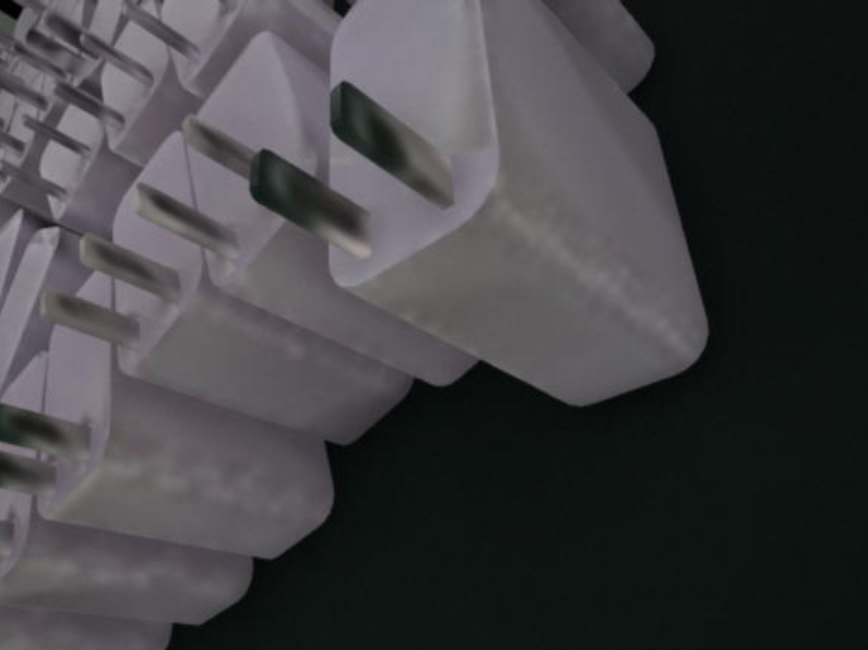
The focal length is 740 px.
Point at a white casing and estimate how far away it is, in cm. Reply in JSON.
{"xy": [538, 255], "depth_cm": 8.4}
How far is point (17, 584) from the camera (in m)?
0.14
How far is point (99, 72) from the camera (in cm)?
21.2
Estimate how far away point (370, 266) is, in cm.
8.7
